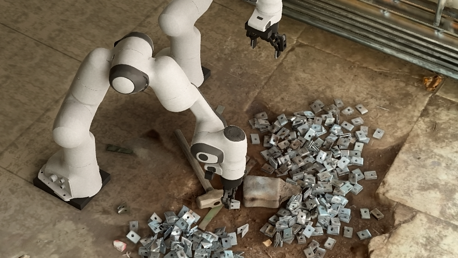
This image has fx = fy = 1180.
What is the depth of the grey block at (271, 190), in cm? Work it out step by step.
Physical size ≈ 11.1 cm
Edge pixels: (271, 208), (272, 177)
Size in the image = √((272 − 271)² + (208 − 177)²) = 31 px
Distance = focal length × physical size / size in the image = 1180 × 11.1 / 31 = 422.5 cm
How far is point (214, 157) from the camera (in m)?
3.73
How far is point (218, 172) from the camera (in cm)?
381.3
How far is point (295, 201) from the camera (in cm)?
402.7
